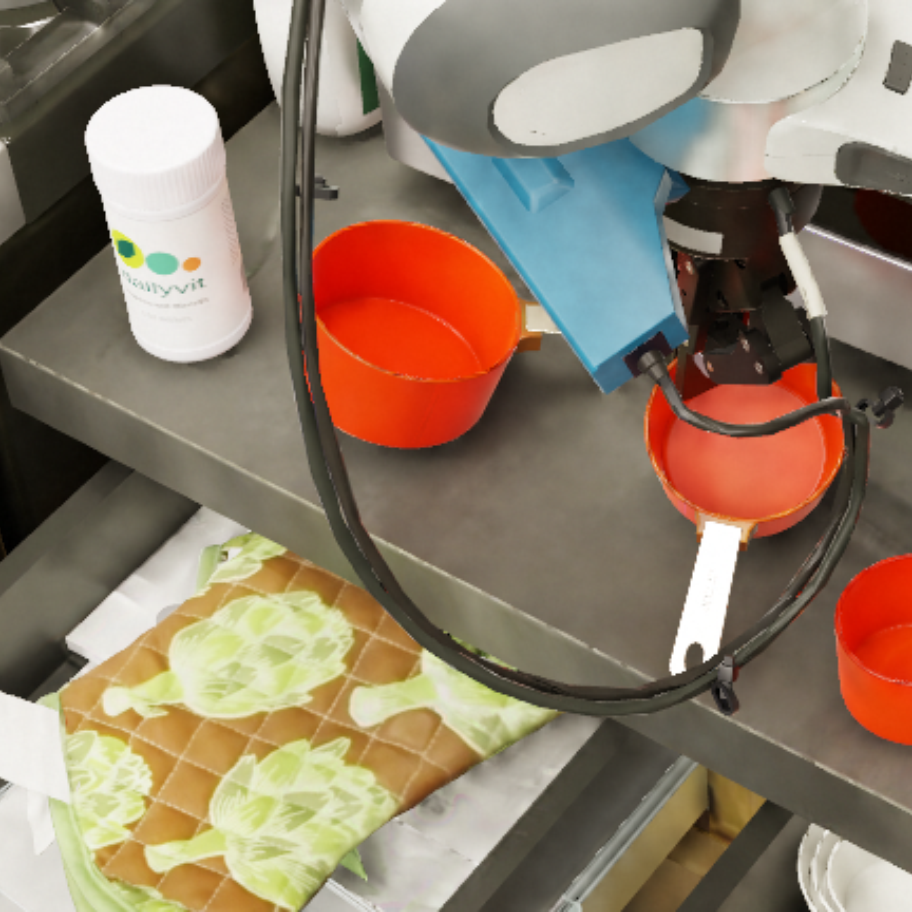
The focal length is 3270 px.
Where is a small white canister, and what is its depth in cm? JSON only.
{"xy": [195, 239], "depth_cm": 131.7}
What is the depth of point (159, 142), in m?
1.294
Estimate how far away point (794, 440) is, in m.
1.294
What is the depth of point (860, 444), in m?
1.145
